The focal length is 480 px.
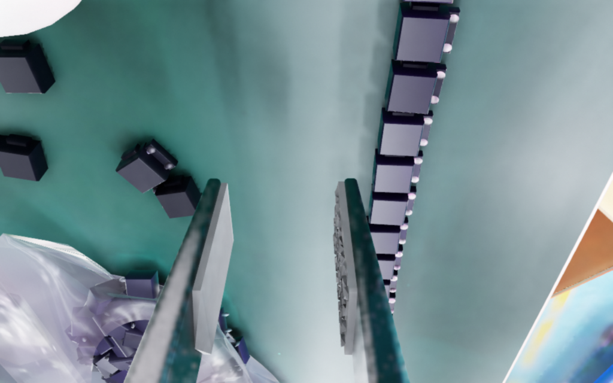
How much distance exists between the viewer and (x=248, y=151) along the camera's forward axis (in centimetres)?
20.0

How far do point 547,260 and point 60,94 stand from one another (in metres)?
0.23

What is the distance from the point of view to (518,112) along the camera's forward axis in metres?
0.18

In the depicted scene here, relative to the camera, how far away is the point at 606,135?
18.2 centimetres

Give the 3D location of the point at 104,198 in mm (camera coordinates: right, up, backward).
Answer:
(-94, -3, -226)

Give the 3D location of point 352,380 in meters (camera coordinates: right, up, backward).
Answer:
(0.032, -0.128, -0.328)

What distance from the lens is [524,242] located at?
22.4 centimetres

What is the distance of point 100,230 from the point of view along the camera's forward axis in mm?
242

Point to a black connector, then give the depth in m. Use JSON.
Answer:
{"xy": [419, 87], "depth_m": 0.162}

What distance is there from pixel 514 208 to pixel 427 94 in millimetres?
79

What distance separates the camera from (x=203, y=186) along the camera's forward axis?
0.22 m

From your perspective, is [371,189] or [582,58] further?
[371,189]

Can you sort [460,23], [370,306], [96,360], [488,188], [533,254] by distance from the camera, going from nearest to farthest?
[370,306] < [460,23] < [488,188] < [533,254] < [96,360]

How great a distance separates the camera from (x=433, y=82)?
0.525 ft

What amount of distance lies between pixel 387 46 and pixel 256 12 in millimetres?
45

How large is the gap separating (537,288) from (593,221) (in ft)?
2.96

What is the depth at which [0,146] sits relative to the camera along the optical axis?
0.20 metres

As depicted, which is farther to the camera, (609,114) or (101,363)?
(101,363)
